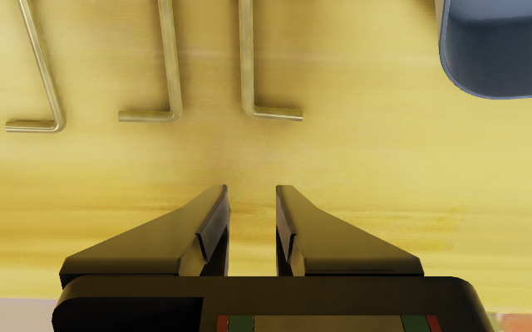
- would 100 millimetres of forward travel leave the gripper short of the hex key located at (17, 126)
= no
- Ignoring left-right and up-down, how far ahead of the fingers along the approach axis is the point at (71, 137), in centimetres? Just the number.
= 9.2
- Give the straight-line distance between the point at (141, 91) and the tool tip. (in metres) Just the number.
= 0.099
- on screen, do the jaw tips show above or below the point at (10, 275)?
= above
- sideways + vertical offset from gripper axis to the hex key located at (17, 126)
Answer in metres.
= left 0.109; down 0.014
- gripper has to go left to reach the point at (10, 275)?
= yes
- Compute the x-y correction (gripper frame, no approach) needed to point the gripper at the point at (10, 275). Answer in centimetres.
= left 15.0; down 12.8
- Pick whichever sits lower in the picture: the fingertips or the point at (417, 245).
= the point at (417, 245)
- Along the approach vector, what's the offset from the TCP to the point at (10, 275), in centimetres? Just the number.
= 11.7
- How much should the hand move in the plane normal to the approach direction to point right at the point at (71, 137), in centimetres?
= left 8.7; down 2.3
